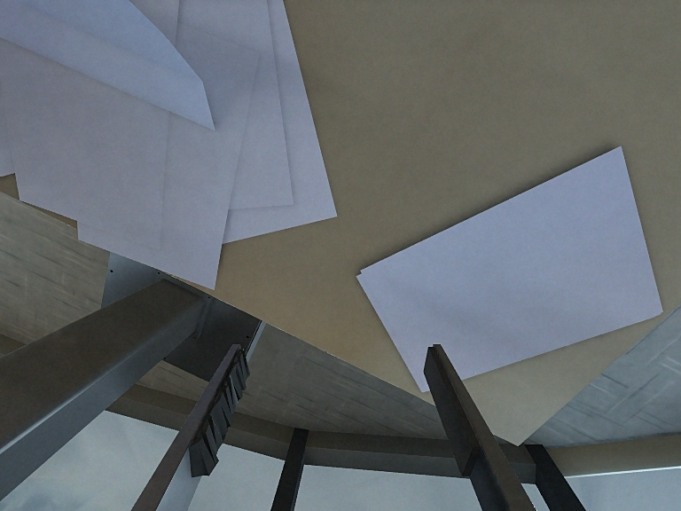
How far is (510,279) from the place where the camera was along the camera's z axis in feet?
0.970

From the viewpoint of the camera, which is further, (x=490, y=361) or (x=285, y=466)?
(x=285, y=466)

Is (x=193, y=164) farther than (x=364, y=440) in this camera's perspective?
No

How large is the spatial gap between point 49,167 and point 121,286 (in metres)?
0.625

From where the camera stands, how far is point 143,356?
1.868 ft

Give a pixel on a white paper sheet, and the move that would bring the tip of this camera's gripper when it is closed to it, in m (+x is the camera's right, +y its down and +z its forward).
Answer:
(80, 133), offset (-0.315, -0.205, 0.163)

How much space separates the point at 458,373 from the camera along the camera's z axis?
34.3 cm

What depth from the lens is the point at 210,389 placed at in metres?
0.104

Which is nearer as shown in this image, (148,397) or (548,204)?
(548,204)

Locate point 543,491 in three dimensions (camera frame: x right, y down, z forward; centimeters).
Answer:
(101.9, 118.8, 121.3)

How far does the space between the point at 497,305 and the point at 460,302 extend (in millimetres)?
46

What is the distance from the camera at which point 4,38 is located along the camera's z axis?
269 millimetres

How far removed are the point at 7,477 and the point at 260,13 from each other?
2.400ft

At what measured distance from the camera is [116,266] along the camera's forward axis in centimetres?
76.9

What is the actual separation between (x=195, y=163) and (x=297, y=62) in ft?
0.538

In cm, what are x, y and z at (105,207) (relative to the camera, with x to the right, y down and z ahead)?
(-31.3, -6.5, 32.2)

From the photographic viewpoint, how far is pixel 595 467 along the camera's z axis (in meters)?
1.198

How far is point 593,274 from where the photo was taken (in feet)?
0.931
